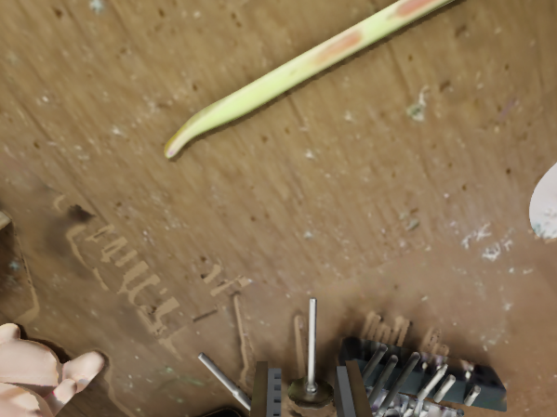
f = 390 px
Q: distance between the bright burrs near <433, 379> and point <43, 255>, in mm? Number only.
146
Point <16, 118> is how far from point <494, 78>, in mm? Number only.
144
Is point <43, 64> farther from the camera than the bright burrs near <433, 379>? (yes/no)
No.
Could you tell me how far apart point <43, 64> and point <437, 347> really are, in mm? Number only.
169
